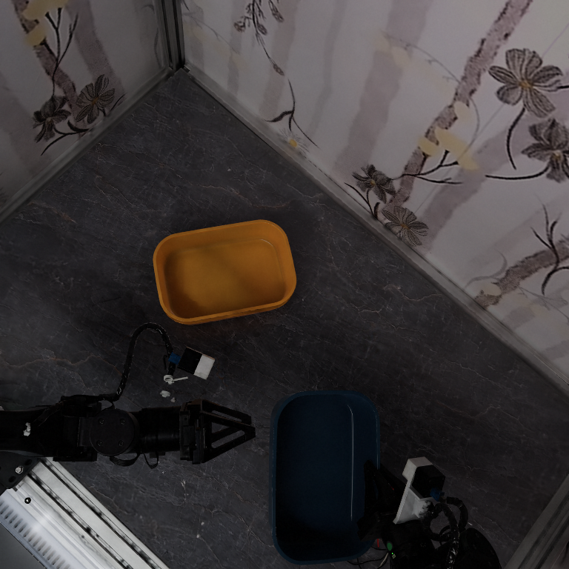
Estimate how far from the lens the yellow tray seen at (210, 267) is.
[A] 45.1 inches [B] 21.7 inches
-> [A] 45.1 inches
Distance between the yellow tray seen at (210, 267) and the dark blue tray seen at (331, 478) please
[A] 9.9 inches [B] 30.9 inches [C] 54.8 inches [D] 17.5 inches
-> [D] 17.5 inches
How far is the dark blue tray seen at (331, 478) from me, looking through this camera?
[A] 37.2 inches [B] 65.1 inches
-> [A] 37.2 inches
